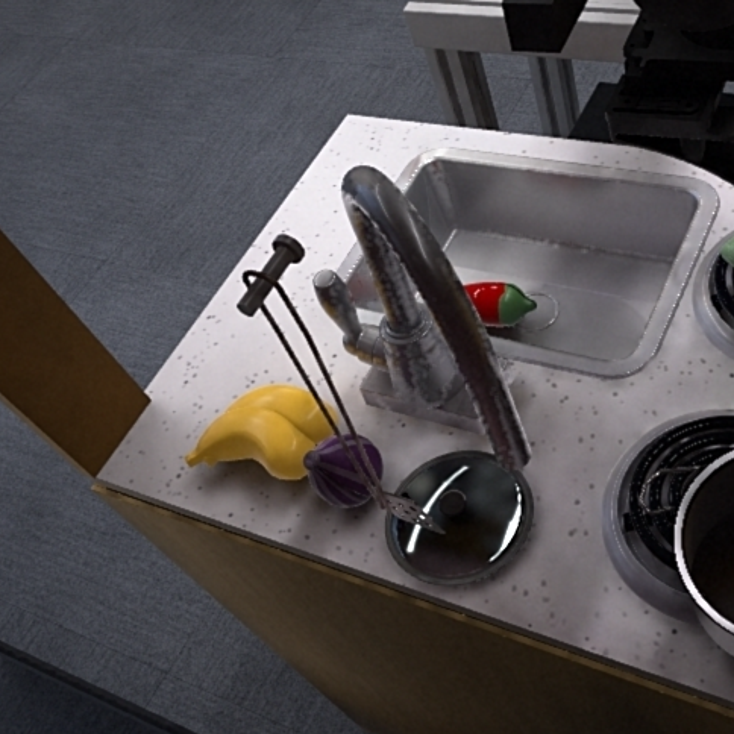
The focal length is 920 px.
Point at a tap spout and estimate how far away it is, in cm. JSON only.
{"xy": [392, 225], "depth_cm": 37.5}
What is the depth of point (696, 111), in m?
0.43
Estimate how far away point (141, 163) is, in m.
1.82
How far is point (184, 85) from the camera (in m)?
1.95
